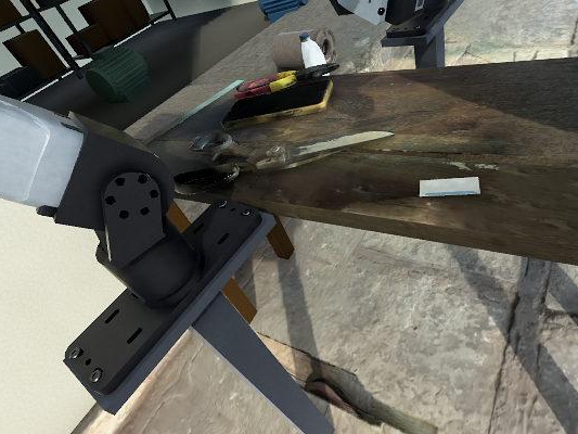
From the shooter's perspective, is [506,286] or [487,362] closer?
[487,362]

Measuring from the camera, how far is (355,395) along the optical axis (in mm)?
699

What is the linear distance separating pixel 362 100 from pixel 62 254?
0.62m

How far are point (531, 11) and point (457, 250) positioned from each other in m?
1.40

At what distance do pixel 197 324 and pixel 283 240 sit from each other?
0.64 metres

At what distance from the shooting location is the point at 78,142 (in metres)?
0.22

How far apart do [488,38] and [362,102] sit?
141.0 cm

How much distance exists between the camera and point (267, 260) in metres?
1.04

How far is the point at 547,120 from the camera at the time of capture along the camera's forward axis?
330 millimetres

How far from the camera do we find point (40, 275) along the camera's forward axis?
676 mm

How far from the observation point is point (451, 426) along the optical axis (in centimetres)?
60.6

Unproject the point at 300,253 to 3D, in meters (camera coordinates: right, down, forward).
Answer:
(0.036, 0.104, 1.011)

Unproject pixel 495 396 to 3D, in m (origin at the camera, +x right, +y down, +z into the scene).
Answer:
(0.372, 0.324, 0.613)

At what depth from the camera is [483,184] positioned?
0.30 metres

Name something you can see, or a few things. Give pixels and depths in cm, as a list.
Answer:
- black phone [312,94]: 51.3 cm
- large metal scissors [259,160]: 42.3 cm

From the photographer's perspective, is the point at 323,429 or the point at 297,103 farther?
the point at 323,429

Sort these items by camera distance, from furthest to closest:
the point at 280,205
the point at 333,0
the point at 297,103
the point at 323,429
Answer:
1. the point at 323,429
2. the point at 297,103
3. the point at 280,205
4. the point at 333,0

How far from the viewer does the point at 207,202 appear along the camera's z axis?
457mm
